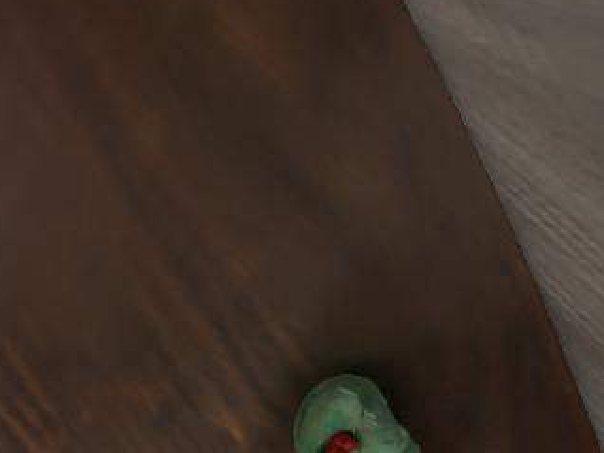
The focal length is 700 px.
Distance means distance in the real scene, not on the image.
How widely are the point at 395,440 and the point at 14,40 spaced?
0.153 meters

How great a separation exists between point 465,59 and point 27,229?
131 mm

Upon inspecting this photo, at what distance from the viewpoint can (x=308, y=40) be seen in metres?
0.191

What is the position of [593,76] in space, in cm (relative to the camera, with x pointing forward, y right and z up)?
(11.4, 5.2, 2.5)

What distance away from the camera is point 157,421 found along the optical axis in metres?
0.211

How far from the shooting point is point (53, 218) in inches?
7.59

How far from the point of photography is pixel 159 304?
20.2 centimetres

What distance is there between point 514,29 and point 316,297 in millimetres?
103

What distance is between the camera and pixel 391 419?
0.608 ft

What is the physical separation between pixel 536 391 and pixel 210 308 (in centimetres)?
11.4

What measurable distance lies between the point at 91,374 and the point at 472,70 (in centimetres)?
14.2

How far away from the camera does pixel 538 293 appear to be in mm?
218

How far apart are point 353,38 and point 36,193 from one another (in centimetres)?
10.2

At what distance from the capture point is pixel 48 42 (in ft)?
0.596

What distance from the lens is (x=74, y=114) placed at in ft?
0.614

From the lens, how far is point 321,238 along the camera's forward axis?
0.670 ft

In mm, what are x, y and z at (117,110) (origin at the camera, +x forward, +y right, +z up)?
(189, -52, 32)

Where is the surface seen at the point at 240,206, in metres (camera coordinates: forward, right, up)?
(0.199, -0.018, 0.006)
